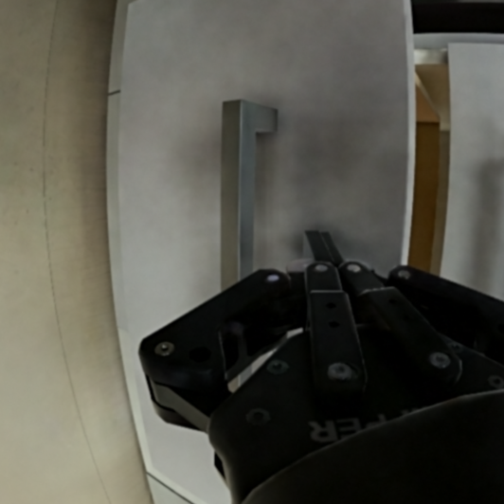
Question: the point at (171, 230) or the point at (473, 203) closer to fingers
Answer: The point at (171, 230)

Question: is the point at (355, 20) more right than the gripper fingers
(Y/N)
Answer: Y

Question: How far ahead along the tool axis is the point at (355, 20) from the TCP (millimeters)?
Answer: 19 mm

Question: Tell me whether the point at (355, 20) is above or below the gripper axis in the wrist view, and how far. I need it in millimeters.
Answer: 113 mm up

